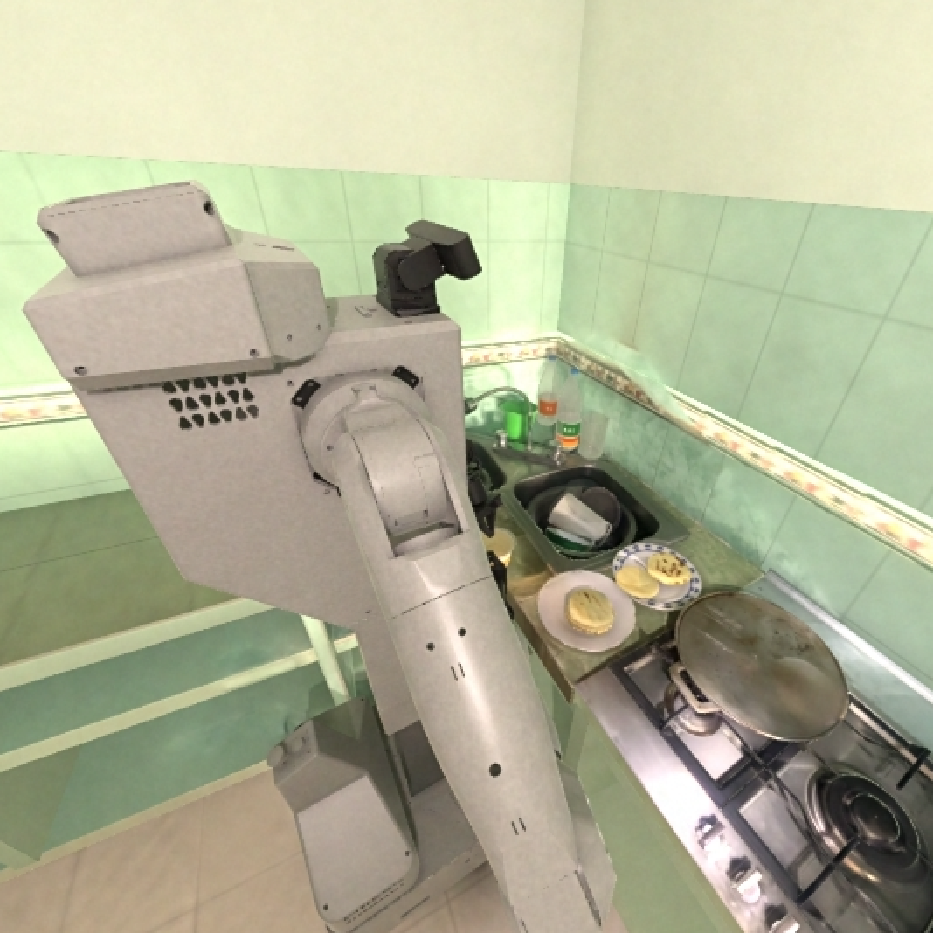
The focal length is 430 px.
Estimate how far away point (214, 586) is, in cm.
56.0
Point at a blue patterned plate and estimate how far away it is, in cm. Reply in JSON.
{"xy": [642, 554], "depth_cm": 114.6}
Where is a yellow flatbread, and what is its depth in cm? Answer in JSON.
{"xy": [584, 601], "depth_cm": 95.0}
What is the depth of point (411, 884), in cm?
106.7
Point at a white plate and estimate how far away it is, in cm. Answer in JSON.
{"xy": [545, 607], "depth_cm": 98.1}
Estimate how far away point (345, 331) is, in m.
0.497
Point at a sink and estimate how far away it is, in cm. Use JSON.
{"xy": [582, 472], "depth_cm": 150.6}
